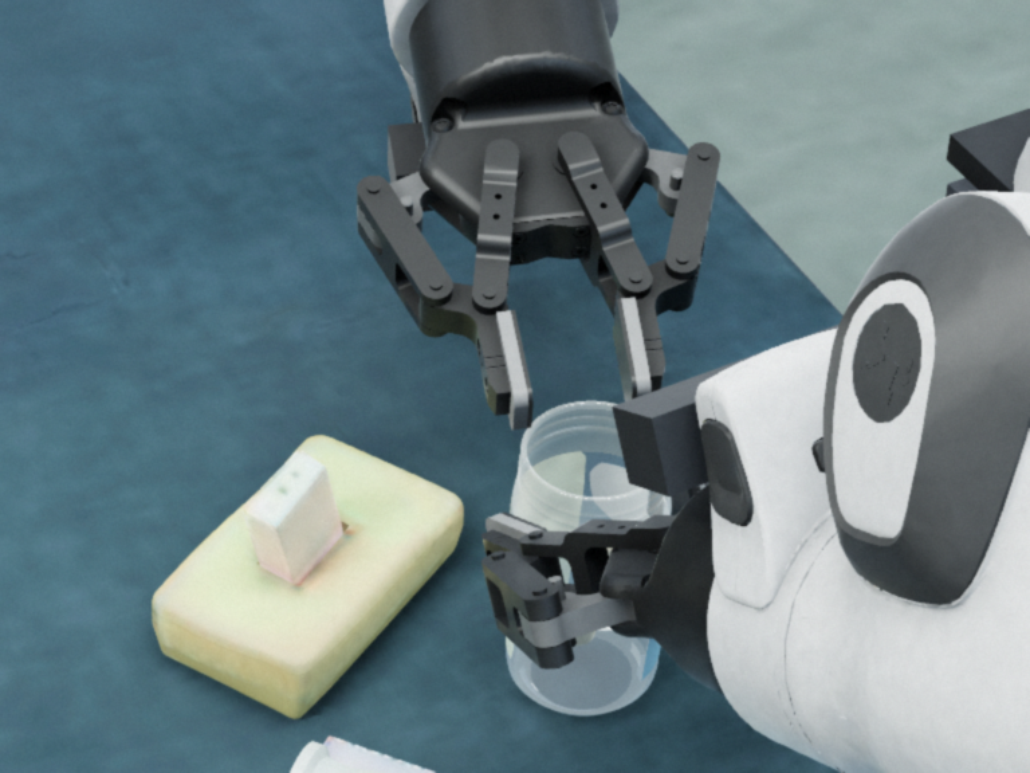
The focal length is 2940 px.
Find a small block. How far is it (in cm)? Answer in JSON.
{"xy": [286, 533], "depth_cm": 107.3}
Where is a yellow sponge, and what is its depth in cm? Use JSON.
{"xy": [242, 640], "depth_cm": 107.2}
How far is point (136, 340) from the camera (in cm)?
124.1
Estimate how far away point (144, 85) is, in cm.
137.7
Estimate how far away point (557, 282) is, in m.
1.276
